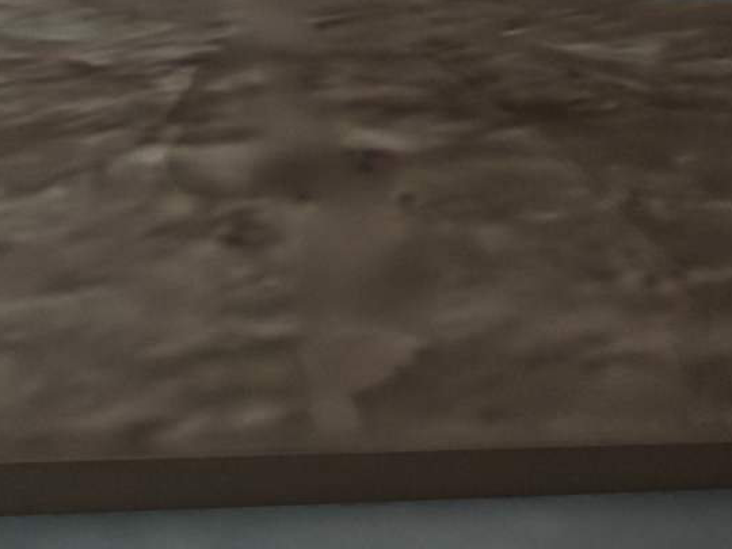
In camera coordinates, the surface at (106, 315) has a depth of 5.2in.
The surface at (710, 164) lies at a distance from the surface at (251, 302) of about 4.7in.
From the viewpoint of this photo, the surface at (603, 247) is 6.0in away.
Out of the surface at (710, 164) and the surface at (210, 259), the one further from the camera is the surface at (710, 164).
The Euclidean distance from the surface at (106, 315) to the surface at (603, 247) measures 4.0in.
